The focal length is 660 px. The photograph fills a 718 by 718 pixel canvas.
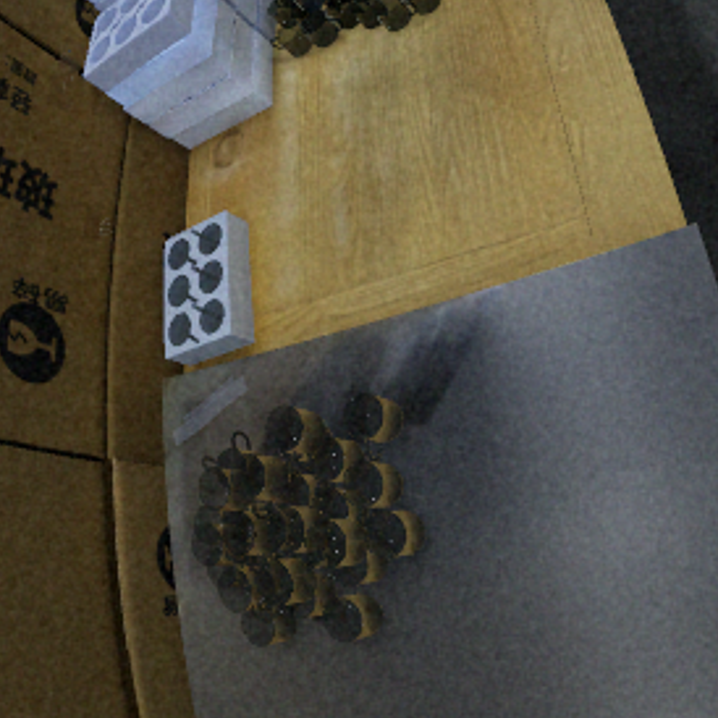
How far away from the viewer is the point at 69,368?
93.3 cm

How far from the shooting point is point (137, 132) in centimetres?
112.8

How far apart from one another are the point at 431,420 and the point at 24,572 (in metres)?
0.57

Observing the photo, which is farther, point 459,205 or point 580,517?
point 459,205

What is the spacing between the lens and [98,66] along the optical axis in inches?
38.44

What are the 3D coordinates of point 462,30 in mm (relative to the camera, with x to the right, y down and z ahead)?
(150, -509, 934)

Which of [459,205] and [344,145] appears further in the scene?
[344,145]

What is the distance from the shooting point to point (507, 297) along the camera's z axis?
750 mm

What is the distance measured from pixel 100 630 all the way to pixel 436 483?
1.742ft

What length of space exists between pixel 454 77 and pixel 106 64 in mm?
578

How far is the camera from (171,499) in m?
0.99

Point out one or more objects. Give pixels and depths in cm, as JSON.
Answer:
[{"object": "white foam tray", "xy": [153, 3], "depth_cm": 93.9}]

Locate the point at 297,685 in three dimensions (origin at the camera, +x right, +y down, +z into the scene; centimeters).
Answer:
(-9.8, 43.1, 81.4)

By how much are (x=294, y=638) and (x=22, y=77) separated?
90.7 centimetres

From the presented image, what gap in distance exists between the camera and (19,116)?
90.7 centimetres

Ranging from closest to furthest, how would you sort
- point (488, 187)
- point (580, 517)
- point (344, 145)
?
point (580, 517) < point (488, 187) < point (344, 145)

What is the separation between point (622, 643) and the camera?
2.009 feet

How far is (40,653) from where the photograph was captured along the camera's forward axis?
2.511 feet
